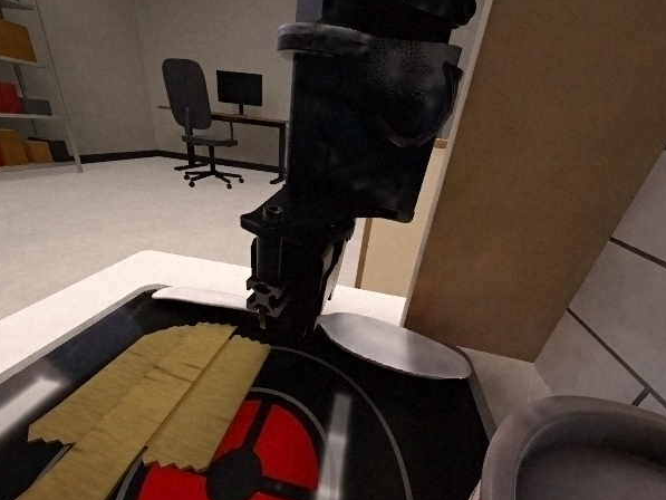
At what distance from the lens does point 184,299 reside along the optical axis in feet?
0.46

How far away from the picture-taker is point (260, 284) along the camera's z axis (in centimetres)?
7.4

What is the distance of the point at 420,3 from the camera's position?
0.241 feet

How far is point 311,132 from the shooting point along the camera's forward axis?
0.290 ft

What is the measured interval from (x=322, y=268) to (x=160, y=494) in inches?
3.08

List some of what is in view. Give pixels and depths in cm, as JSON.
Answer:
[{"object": "grey spoon", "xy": [409, 346], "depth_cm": 13.4}]

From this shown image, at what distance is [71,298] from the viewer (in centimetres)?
15.5

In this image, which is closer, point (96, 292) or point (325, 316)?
point (325, 316)

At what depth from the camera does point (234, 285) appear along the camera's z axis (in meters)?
0.18

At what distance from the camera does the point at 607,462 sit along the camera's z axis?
49mm

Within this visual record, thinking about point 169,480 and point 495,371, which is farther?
point 495,371

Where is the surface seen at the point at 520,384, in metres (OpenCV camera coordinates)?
(0.092, 0.066, 0.133)

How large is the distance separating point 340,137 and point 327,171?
0.01 m

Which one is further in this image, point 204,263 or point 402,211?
point 204,263

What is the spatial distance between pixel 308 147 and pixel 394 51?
35 mm

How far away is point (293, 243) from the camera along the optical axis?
0.290 feet

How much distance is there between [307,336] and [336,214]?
0.181 feet

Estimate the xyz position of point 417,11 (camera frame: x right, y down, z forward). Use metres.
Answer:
(0.023, -0.065, 0.075)
